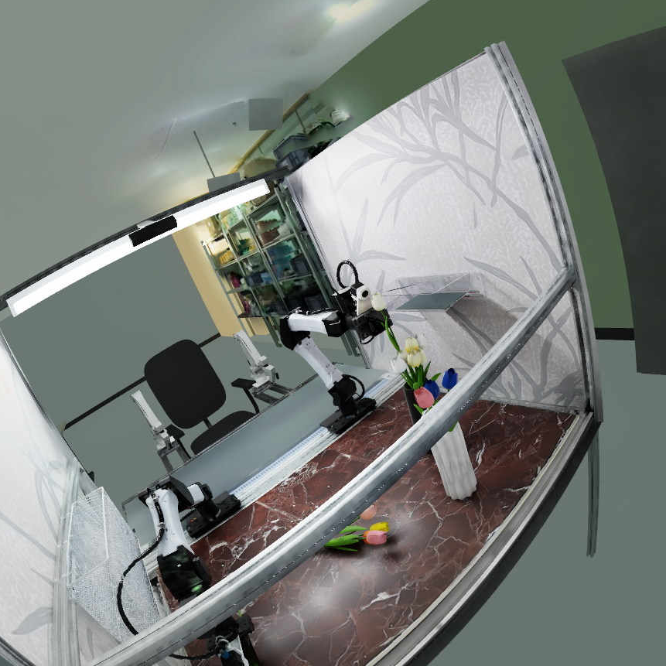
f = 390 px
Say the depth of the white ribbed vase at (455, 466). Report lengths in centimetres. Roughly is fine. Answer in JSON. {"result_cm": 80}
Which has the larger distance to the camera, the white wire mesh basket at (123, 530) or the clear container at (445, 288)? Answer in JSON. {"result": "clear container"}
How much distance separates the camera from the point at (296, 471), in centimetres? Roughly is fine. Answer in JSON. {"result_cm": 123}
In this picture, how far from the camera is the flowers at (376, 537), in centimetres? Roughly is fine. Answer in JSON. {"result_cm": 77}
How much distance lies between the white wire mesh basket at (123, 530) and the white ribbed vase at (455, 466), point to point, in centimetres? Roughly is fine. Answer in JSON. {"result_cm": 78}
